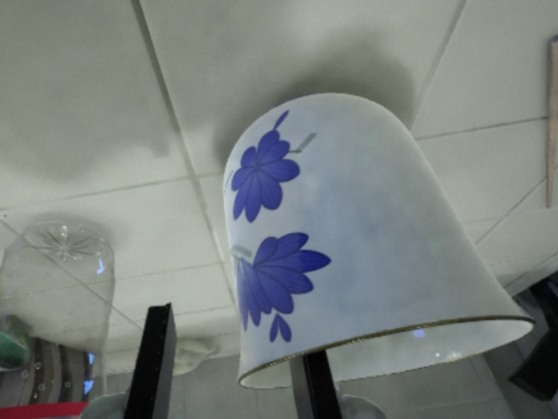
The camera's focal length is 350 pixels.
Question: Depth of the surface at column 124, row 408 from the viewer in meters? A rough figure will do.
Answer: 0.08

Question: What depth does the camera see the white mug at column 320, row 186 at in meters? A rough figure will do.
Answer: 0.11

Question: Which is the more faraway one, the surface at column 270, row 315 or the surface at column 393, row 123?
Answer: surface at column 393, row 123

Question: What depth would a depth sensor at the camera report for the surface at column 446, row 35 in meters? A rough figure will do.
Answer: 0.14

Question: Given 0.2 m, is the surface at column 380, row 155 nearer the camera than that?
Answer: yep

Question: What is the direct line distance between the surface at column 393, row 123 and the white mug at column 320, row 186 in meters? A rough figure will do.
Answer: 0.04

